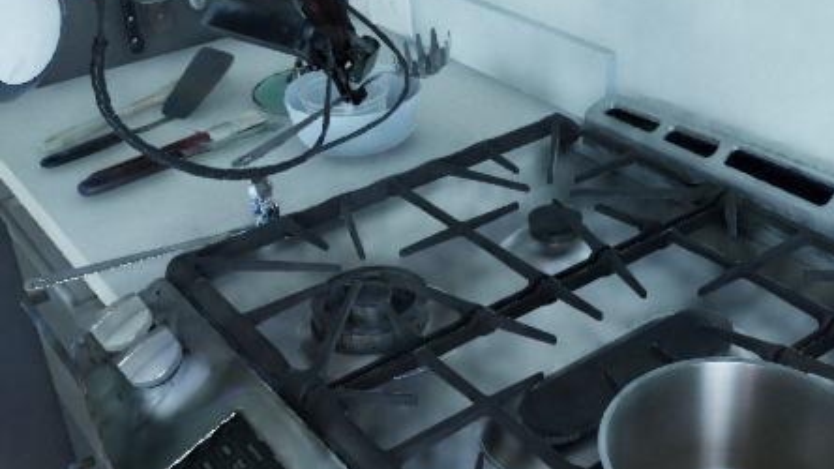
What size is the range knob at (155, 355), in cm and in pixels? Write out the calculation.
True size ≈ 5.2 cm
Edges: (128, 378), (175, 339)
Size in the image = √((175 - 128)² + (378 - 339)²) = 61 px
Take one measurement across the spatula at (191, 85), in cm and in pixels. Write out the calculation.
True size ≈ 13.9 cm
Edges: (159, 125), (221, 50)
Size in the image = √((221 - 159)² + (125 - 50)²) = 97 px
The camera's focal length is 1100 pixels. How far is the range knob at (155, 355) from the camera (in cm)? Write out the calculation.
Distance from the camera = focal length × true size / size in the image = 1100 × 5.2 / 61 = 93.8 cm
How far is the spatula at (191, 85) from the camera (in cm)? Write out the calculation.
Distance from the camera = focal length × true size / size in the image = 1100 × 13.9 / 97 = 157.6 cm
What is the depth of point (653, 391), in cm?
73.5
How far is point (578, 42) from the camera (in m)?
1.41
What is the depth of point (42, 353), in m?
1.80
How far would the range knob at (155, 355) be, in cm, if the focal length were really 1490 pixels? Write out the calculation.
Distance from the camera = focal length × true size / size in the image = 1490 × 5.2 / 61 = 127.0 cm
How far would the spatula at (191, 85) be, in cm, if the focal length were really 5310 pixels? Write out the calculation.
Distance from the camera = focal length × true size / size in the image = 5310 × 13.9 / 97 = 760.9 cm
